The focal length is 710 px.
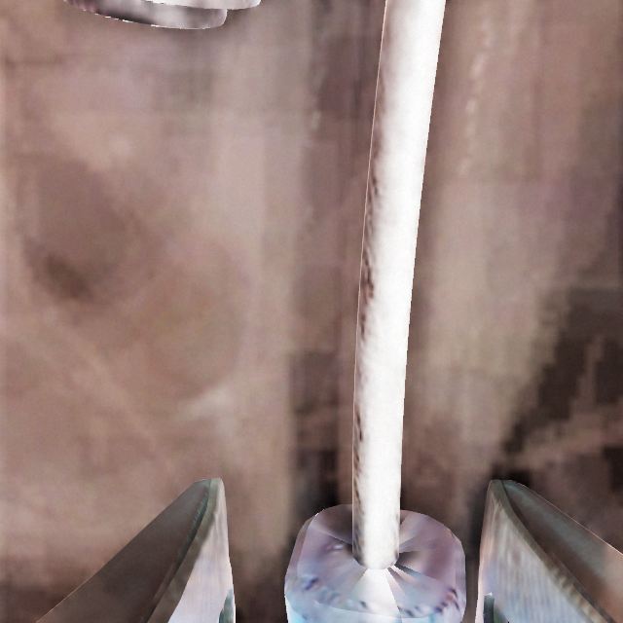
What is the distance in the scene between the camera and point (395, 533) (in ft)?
0.235

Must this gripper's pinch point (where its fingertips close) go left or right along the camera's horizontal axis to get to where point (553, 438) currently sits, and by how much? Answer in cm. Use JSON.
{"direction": "right", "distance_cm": 2.2}

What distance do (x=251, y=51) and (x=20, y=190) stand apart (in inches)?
1.18

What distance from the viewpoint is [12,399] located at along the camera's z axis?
0.288 feet

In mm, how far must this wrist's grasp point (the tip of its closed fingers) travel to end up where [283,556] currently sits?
13

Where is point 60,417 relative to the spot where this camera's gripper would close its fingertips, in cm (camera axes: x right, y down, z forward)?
(-3.5, -1.2, 0.7)

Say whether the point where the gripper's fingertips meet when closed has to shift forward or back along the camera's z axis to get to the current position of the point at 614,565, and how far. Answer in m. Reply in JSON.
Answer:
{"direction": "back", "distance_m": 0.023}

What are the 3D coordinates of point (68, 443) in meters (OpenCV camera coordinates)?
(-0.031, 0.017, 0.089)

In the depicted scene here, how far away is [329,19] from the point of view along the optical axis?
0.065m

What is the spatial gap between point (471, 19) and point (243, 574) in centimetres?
7.1

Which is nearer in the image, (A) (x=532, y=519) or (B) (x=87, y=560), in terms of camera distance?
(A) (x=532, y=519)

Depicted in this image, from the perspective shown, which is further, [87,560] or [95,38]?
[87,560]

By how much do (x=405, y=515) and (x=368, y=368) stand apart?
0.025 metres

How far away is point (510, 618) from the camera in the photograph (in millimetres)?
65

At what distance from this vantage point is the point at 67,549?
0.096 metres

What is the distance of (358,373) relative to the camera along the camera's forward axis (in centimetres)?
6.5

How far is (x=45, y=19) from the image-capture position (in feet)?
0.228

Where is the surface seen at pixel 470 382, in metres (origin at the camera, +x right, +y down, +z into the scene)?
(0.017, 0.008, 0.076)

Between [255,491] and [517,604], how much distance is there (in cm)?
3.4

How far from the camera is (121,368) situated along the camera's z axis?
8.3 cm

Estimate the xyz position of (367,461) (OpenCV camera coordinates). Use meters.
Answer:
(0.005, 0.014, 0.068)

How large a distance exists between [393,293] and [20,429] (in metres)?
0.055

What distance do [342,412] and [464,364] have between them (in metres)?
0.015

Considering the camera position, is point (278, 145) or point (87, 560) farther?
point (87, 560)

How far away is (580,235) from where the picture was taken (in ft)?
0.223
